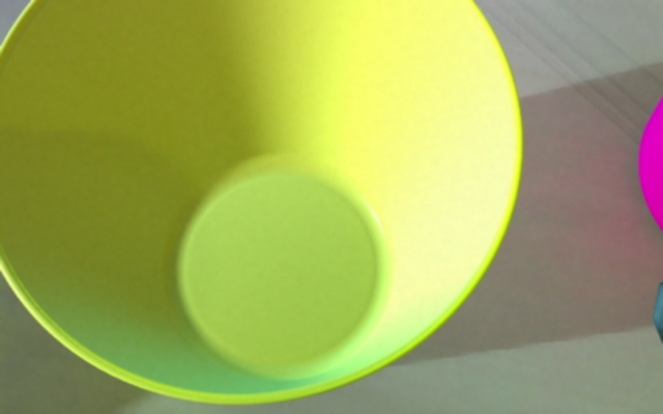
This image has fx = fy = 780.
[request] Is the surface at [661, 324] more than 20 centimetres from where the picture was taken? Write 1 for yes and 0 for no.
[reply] 0
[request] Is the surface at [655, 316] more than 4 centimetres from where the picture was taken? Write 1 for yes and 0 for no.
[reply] 1
